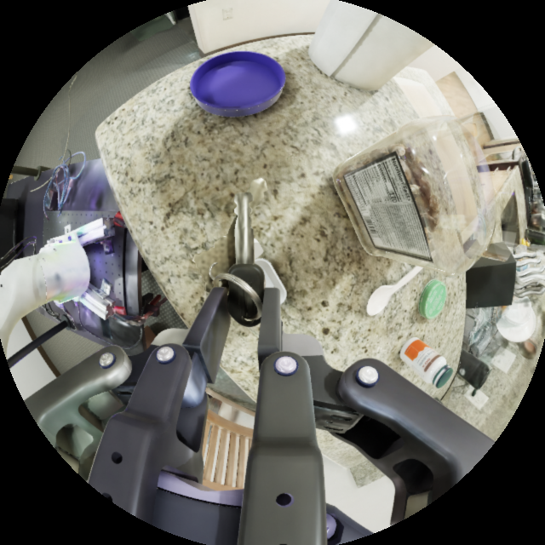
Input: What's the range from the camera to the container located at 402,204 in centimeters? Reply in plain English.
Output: 11.6cm, roughly.
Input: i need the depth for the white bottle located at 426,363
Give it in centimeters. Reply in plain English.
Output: Its depth is about 21.4cm.
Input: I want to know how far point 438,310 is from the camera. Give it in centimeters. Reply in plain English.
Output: 25.4cm.
